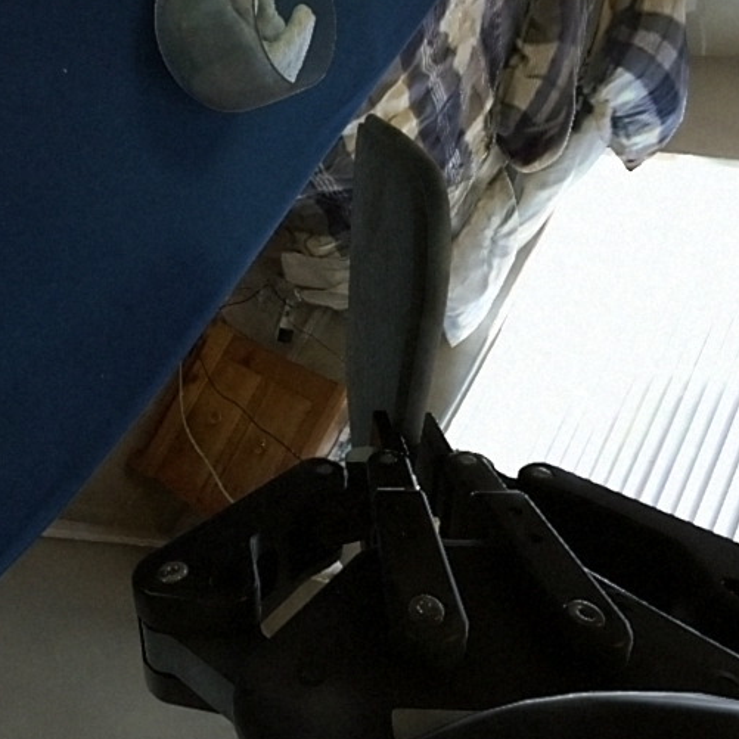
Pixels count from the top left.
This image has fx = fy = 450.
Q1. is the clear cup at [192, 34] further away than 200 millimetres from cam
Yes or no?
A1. Yes

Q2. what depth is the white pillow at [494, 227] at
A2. ~1283 millimetres

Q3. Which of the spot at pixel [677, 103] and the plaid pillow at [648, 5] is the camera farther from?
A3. The spot at pixel [677, 103]

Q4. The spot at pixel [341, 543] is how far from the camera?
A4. ~120 millimetres

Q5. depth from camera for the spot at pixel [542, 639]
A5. ~75 millimetres

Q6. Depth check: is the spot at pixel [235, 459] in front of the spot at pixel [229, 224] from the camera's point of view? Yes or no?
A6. No

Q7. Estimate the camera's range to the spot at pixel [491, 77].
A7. ~1154 millimetres

